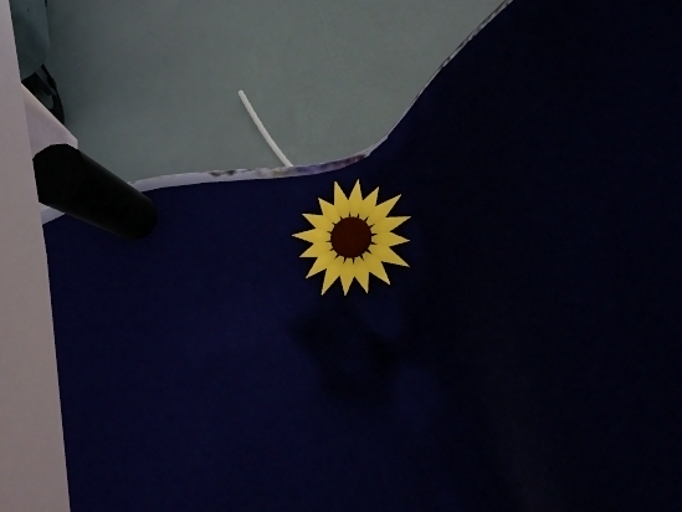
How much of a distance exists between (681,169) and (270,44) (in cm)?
106.2

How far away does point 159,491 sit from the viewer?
36.8 cm

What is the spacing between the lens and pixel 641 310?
0.192 m

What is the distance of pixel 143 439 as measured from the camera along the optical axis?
0.383m

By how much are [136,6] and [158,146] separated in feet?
1.359

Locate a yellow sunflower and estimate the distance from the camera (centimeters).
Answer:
(357, 234), 38.4 centimeters

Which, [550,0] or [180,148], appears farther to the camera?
[180,148]

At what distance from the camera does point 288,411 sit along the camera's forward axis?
383 mm

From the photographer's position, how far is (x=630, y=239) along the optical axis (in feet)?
0.665

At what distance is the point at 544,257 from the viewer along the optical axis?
0.247 metres

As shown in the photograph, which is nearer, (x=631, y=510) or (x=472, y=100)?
(x=631, y=510)

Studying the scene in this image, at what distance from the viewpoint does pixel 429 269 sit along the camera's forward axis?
0.369 meters

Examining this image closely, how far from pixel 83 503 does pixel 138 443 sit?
56 mm

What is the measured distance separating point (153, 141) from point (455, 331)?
2.838 feet

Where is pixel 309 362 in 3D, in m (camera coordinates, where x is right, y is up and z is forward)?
(-0.025, -0.086, 0.394)

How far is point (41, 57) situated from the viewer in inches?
31.81

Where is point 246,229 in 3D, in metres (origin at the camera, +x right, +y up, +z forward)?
(-0.082, 0.024, 0.418)

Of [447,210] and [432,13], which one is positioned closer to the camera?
[447,210]
